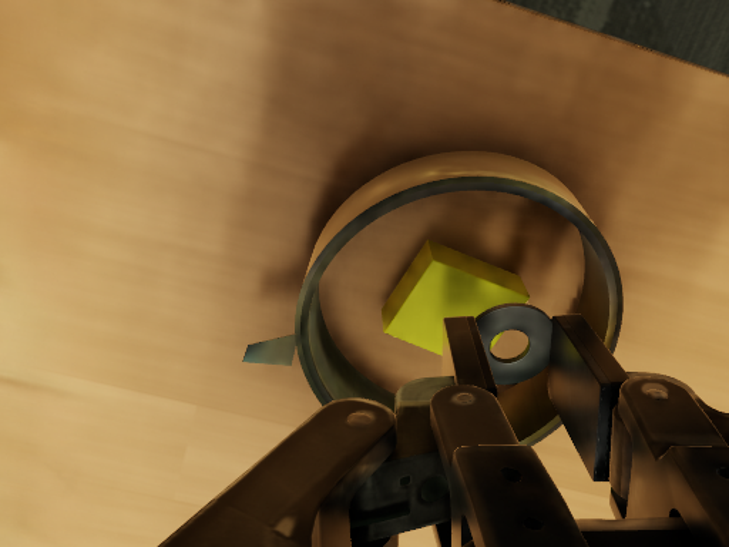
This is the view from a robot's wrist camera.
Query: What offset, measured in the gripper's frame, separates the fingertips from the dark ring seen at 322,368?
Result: Left: 4.6 centimetres, then down: 1.4 centimetres, then forward: 1.9 centimetres.
